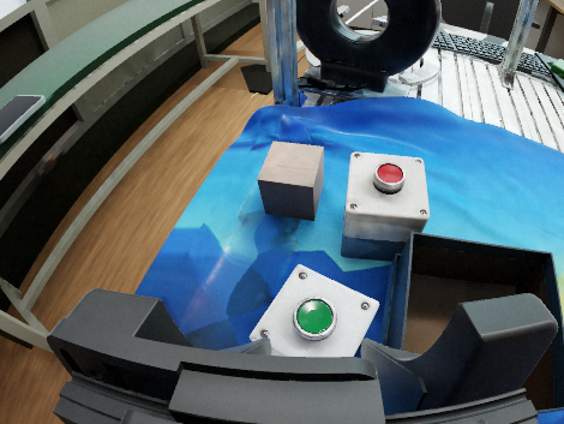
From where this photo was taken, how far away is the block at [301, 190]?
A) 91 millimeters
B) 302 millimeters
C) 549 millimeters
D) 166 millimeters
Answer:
B
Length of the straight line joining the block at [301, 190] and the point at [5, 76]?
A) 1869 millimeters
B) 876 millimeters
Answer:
A
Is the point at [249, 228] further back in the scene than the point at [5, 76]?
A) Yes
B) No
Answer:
B
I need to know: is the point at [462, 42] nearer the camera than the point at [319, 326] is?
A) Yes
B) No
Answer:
B
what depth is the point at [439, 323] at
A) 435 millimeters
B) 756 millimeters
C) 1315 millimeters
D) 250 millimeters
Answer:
D
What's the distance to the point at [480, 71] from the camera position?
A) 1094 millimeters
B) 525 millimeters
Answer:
B
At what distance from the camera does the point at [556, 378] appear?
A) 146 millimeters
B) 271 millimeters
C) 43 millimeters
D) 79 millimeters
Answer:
A
